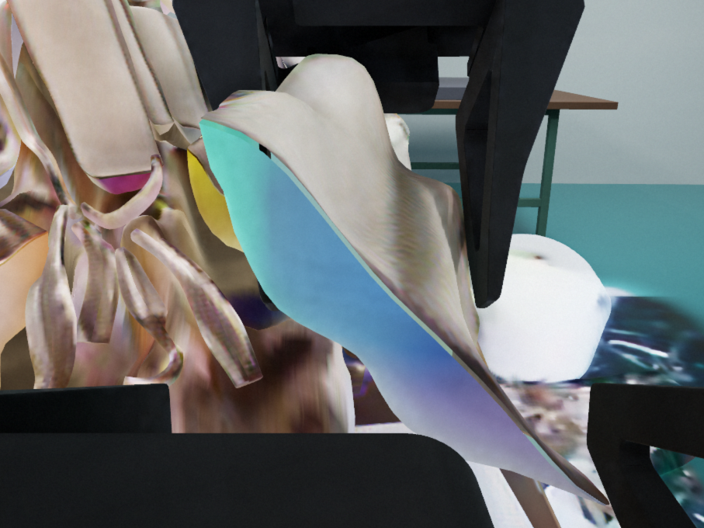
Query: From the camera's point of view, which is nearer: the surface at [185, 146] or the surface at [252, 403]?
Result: Weighing the surface at [185, 146] against the surface at [252, 403] for camera distance, the nearer is the surface at [252, 403].
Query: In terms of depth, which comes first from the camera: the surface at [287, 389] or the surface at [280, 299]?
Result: Comparing the surface at [287, 389] with the surface at [280, 299], the nearer to the camera is the surface at [280, 299].
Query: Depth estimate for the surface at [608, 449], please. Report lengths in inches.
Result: The range from the camera to the surface at [608, 449] is 4.4 in.
